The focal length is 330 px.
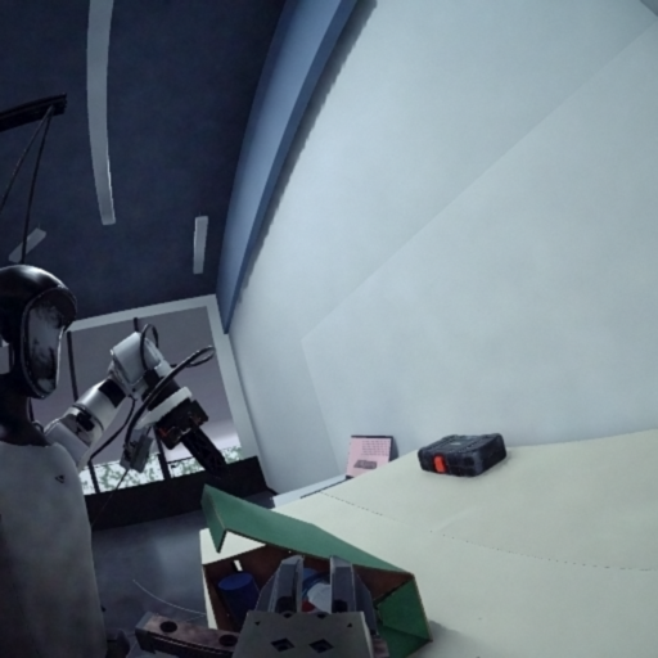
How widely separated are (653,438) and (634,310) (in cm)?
25.5

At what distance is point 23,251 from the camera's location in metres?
0.35

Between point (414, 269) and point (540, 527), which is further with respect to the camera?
point (414, 269)

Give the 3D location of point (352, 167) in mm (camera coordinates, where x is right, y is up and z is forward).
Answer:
(97, 660, 1241)

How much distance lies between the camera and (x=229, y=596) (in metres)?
0.32

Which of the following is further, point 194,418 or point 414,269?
point 414,269

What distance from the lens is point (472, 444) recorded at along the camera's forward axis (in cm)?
74.6

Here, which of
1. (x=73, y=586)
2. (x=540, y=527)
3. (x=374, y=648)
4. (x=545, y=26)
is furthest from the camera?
(x=545, y=26)

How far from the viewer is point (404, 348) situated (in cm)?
118.4

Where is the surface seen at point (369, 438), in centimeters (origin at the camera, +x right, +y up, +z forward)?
(19.3, -52.3, 150.6)

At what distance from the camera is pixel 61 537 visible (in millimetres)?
192

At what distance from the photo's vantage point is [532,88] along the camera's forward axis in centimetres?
51.3

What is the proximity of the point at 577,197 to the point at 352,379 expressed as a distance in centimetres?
126.2

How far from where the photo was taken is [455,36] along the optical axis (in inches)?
24.60

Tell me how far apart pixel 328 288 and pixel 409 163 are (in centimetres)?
81.0

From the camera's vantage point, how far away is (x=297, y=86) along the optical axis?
127.2 cm

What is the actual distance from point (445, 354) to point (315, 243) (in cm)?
96.9

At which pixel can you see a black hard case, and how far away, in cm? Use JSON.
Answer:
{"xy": [462, 458], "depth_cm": 69.2}
